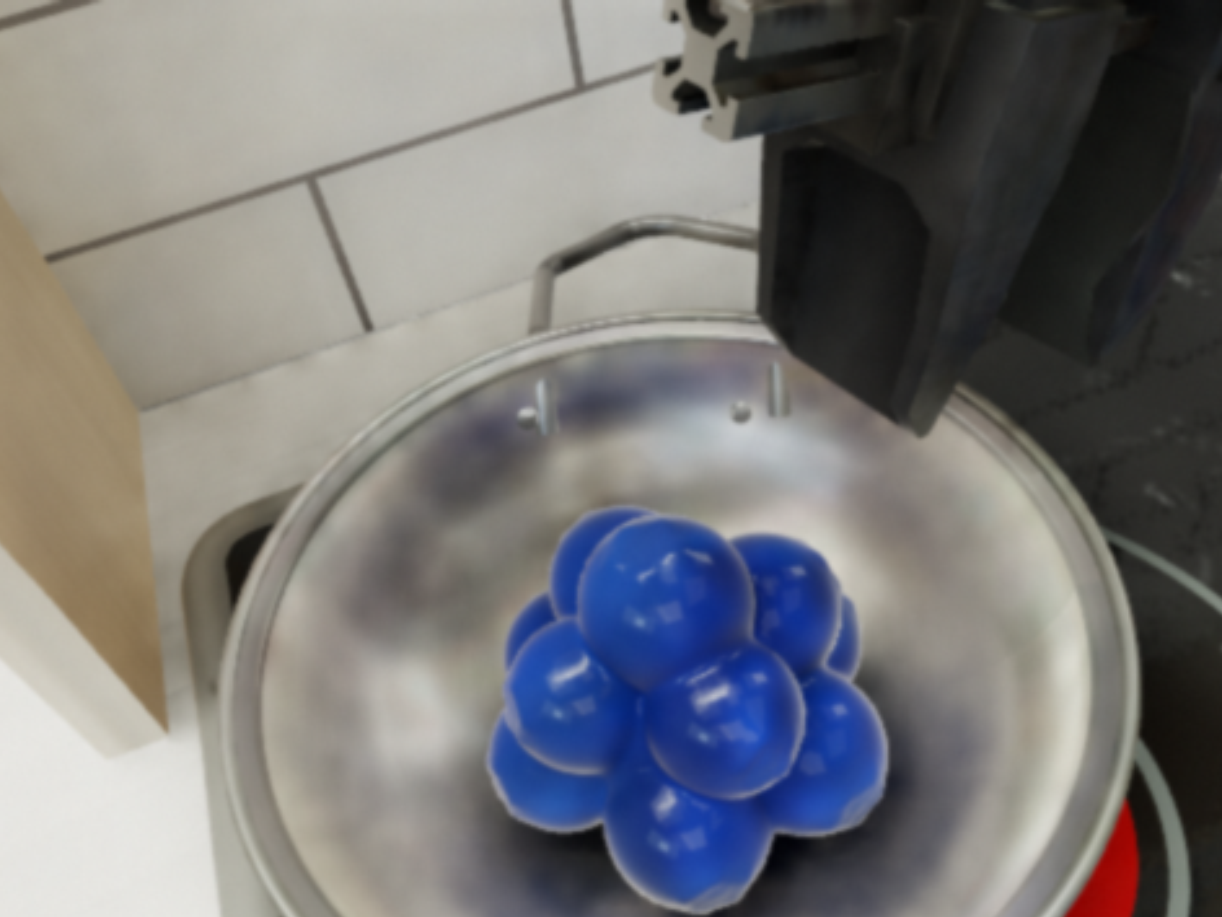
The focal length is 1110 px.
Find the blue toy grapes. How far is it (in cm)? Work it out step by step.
Location: (664, 700)
Endpoints: (504, 679), (887, 752)
Size in pixels = √((887 - 504)² + (752 - 679)²) = 390 px
True size ≈ 4.3 cm
Depth = focal length · true size / size in pixels = 1110 · 4.3 / 390 = 12.2 cm
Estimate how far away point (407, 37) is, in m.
0.178
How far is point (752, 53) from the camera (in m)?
0.084
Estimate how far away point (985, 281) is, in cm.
10.8
